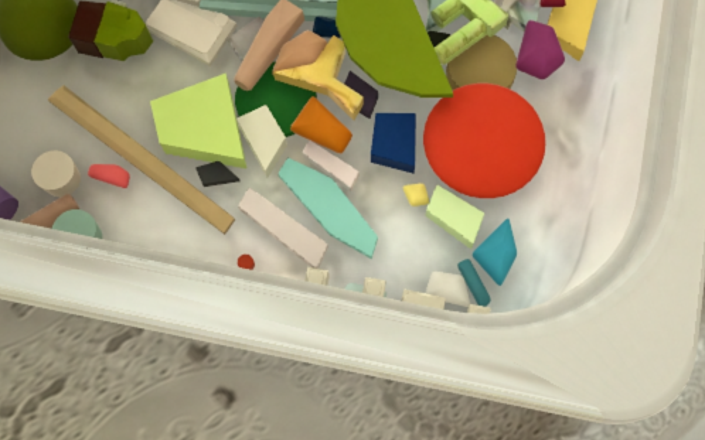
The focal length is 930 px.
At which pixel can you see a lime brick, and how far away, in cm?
(448, 218), 34.8 cm

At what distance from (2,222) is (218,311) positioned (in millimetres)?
78

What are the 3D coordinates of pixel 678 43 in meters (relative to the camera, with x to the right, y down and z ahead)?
(0.106, -0.058, 0.296)

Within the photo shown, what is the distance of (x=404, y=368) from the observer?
256 millimetres

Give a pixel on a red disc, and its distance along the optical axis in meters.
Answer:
(472, 125), 0.351 meters

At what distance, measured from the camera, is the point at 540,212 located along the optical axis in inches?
14.13

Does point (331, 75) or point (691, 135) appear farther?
point (331, 75)

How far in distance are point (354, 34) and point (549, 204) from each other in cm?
10.1

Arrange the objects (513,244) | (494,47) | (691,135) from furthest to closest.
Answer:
1. (494,47)
2. (513,244)
3. (691,135)

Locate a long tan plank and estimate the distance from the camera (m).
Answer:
(106,135), 0.366 m

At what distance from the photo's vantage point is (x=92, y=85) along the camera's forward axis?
37.7cm

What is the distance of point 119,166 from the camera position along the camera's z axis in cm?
36.3

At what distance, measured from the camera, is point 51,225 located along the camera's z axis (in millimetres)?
355

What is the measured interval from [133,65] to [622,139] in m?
0.194

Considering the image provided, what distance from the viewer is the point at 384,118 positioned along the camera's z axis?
0.360 meters

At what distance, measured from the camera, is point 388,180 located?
0.364m

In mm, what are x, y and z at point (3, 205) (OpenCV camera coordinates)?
(-127, -5, 351)

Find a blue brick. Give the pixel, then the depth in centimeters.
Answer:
[392,139], 35.7 centimeters

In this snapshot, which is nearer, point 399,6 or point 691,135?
point 691,135

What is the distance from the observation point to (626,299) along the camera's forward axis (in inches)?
10.26

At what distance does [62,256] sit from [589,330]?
149 millimetres
